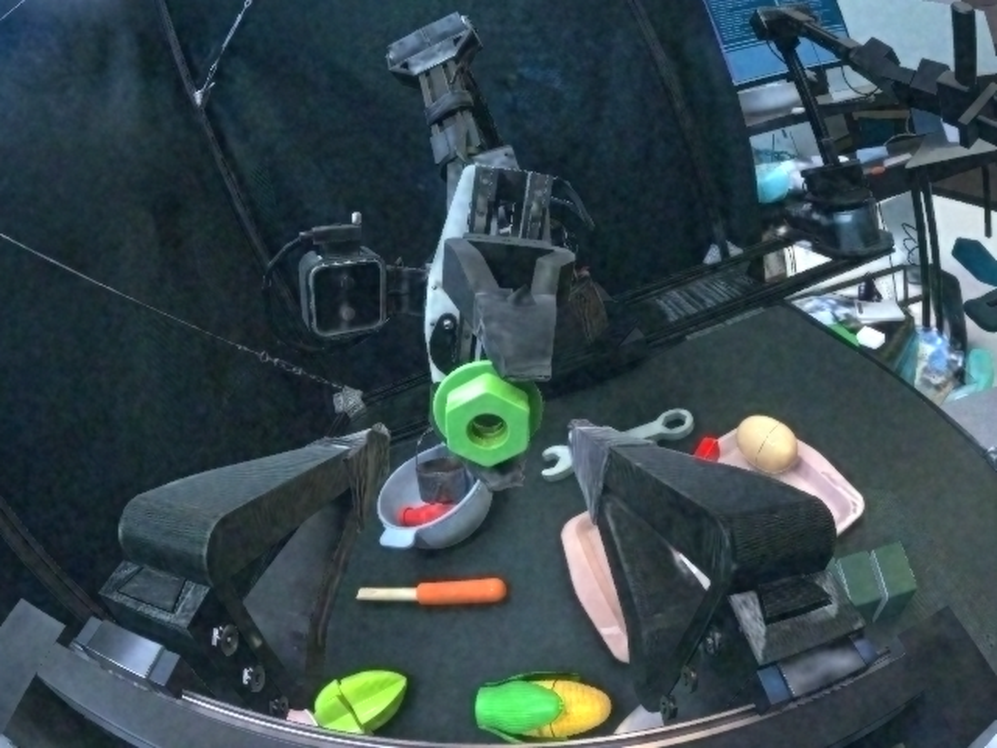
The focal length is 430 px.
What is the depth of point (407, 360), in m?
0.815
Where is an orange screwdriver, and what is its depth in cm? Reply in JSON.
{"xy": [485, 589], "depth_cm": 31.5}
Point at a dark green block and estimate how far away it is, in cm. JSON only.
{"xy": [868, 592], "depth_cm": 15.9}
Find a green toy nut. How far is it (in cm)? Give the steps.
Pixel: (460, 409)
Opposite edges: (437, 390), (532, 436)
Size in the image = √((532 - 437)² + (436 - 390)²) = 106 px
Physical size ≈ 3.2 cm
Distance from the camera = focal length · physical size / size in the image = 430 · 3.2 / 106 = 13.0 cm
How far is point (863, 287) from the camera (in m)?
0.669
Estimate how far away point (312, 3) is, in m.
0.491
